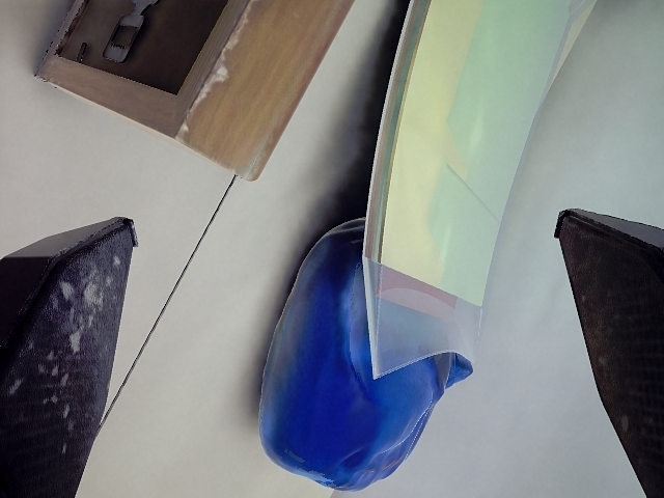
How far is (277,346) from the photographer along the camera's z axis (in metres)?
0.41

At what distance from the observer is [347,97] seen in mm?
382

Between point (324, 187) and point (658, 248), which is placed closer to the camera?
point (658, 248)

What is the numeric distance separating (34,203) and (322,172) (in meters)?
0.19

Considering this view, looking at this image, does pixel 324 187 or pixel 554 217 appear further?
pixel 554 217

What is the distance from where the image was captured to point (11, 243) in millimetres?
244

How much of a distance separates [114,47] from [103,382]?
0.12 meters

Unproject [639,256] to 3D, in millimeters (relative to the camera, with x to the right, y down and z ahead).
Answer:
(39, 1, 80)

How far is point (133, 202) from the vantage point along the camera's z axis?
0.28 meters

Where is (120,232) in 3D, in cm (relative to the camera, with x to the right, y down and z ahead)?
(-3.3, -0.3, 10.0)

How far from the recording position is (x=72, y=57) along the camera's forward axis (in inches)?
8.12

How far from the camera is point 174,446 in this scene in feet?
1.30

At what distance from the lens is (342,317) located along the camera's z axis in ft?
1.19

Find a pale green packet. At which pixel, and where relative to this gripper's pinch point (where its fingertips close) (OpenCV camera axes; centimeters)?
(482,76), offset (10.1, -11.6, 31.9)

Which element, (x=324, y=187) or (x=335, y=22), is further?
(x=324, y=187)

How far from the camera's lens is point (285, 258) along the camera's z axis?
405 millimetres

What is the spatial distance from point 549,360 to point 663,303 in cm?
59.6

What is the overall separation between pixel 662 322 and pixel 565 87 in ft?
2.22
